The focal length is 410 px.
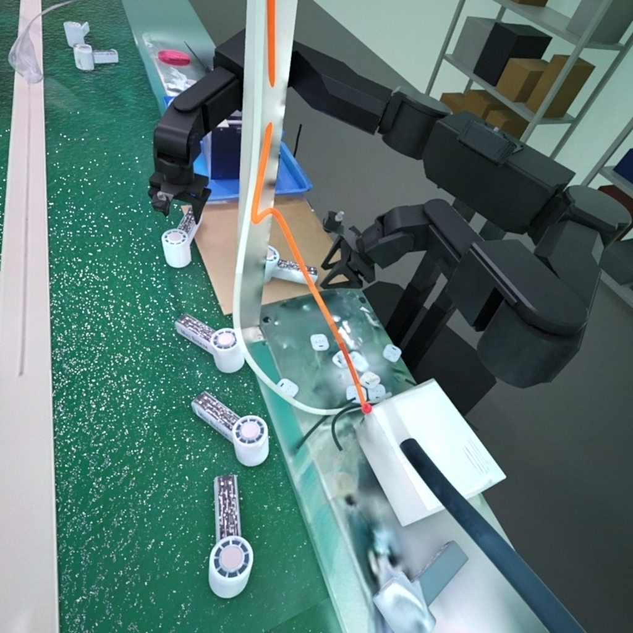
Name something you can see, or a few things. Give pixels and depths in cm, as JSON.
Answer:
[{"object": "pale hose", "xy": [254, 160], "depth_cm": 50.6}, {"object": "white box", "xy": [442, 460], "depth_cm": 58.9}, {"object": "white handheld fan", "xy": [217, 347], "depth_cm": 69.0}, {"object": "orange hose", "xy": [258, 188], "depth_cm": 47.3}]

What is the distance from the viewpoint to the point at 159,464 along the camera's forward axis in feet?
2.02

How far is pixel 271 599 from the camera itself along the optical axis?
537mm

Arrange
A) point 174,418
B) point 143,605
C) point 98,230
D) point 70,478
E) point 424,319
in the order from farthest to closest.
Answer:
point 424,319
point 98,230
point 174,418
point 70,478
point 143,605

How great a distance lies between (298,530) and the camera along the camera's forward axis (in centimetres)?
59.6

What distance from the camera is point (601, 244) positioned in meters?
0.66

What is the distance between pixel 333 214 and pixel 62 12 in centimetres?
174.8

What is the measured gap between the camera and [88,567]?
519 millimetres

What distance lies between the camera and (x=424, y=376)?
4.730 ft

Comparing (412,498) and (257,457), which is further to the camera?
(257,457)

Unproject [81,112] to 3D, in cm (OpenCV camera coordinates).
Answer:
(-68.7, -59.5, 118.5)

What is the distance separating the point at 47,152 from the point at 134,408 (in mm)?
788

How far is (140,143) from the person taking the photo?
1142 mm

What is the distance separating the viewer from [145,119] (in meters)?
1.23

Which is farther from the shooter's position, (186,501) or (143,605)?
(186,501)

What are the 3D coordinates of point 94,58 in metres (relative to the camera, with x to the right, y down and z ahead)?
(-0.735, -0.855, 1.345)

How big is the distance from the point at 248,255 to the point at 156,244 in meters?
0.37

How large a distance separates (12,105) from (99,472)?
1.13 meters
